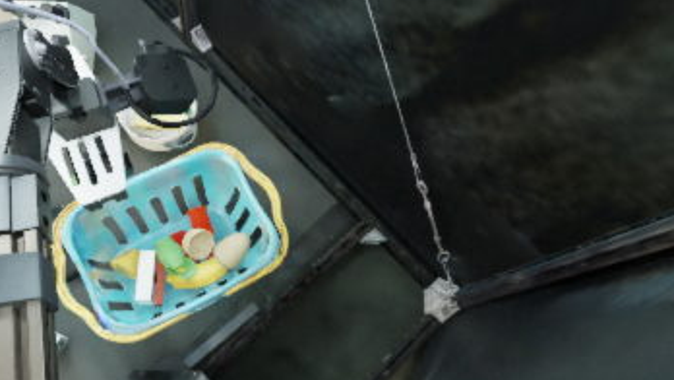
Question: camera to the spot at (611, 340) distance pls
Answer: About 33.1 centimeters.

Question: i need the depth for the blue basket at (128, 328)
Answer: About 53.3 centimeters.

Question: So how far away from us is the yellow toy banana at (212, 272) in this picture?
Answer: About 66.6 centimeters.

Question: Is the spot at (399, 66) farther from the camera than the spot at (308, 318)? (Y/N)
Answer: N.

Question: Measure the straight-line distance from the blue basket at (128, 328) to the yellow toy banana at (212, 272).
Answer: About 15.3 centimeters.

